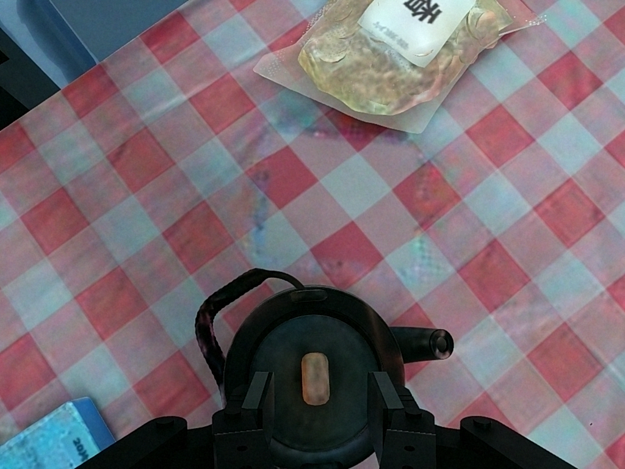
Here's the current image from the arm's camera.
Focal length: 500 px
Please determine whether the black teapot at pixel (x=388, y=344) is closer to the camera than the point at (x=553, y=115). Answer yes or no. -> yes
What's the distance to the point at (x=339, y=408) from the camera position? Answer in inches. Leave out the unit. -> 8.6
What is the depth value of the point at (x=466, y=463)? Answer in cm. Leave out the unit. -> 13.6
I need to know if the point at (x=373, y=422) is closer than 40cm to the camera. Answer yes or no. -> yes
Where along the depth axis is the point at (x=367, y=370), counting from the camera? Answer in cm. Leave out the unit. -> 22.3
